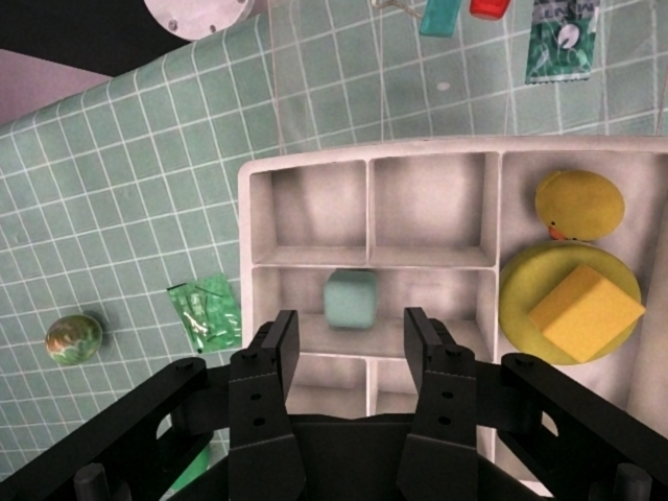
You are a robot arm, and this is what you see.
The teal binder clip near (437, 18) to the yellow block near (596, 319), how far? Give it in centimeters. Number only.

19

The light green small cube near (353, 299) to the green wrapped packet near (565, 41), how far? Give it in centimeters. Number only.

19

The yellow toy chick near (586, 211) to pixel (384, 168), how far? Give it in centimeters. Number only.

9

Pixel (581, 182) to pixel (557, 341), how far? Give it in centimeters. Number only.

7

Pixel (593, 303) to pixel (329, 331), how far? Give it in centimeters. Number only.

13

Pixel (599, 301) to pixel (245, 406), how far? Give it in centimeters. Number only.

15

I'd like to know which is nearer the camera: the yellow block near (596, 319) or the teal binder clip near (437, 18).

yellow block

